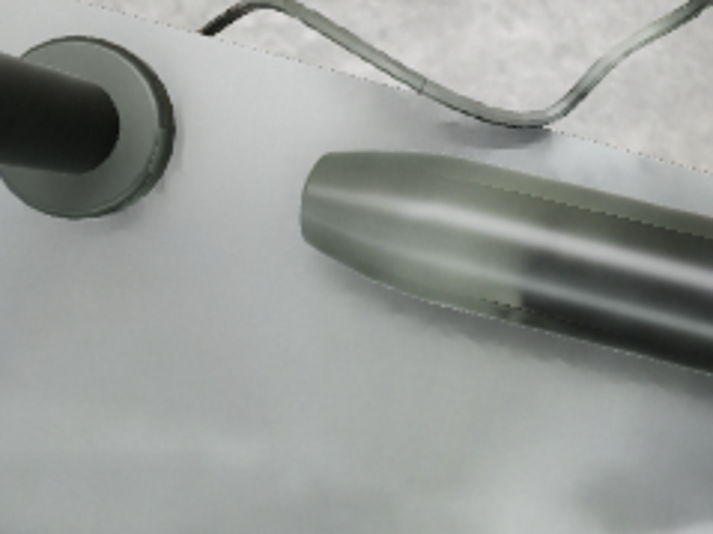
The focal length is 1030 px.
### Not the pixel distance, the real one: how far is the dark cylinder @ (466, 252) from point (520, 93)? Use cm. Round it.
103

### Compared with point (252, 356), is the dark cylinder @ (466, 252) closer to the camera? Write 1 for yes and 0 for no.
1

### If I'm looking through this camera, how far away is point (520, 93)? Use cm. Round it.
124

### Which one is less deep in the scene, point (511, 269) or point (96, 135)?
point (511, 269)

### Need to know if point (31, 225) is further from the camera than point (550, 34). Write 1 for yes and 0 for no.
0

